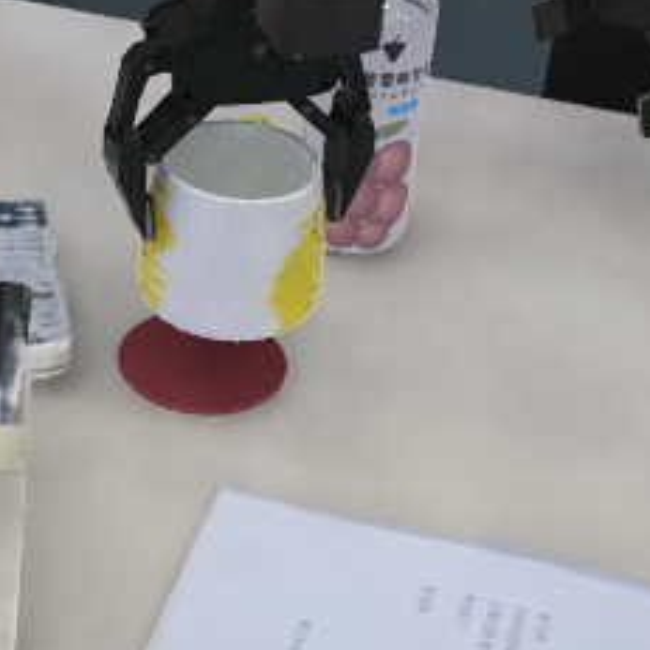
Q: How far into the scene is the spot at (274, 361), counting from the camera?
(1) 0.58 m
(2) 0.29 m
(3) 2.38 m
(4) 1.18 m
A: 4
Q: How far into the scene is the white mug at (254, 170), counting from the camera?
(1) 2.37 m
(2) 1.14 m
A: 2
Q: How far into the scene is the black marker at (12, 344), counting from the camera?
(1) 0.53 m
(2) 1.04 m
A: 2
Q: How far into the scene is the spot at (249, 271), counting from the camera?
(1) 3.57 m
(2) 1.95 m
(3) 1.07 m
(4) 0.59 m
A: 3
Q: How far into the scene is the spot at (628, 595), counting from the camera?
(1) 1.05 m
(2) 0.49 m
A: 1
Q: How far into the scene is the spot at (547, 640), counting from the camera?
(1) 3.34 m
(2) 1.02 m
(3) 0.57 m
(4) 1.85 m
A: 2
Q: What distance separates the spot at (572, 634) from the camera?
(1) 0.38 m
(2) 0.23 m
(3) 1.03 m
(4) 0.62 m
A: 3
Q: From where this photo was taken, how far away is the spot at (144, 218)?
(1) 1.07 m
(2) 2.29 m
(3) 0.23 m
(4) 0.50 m
A: 1
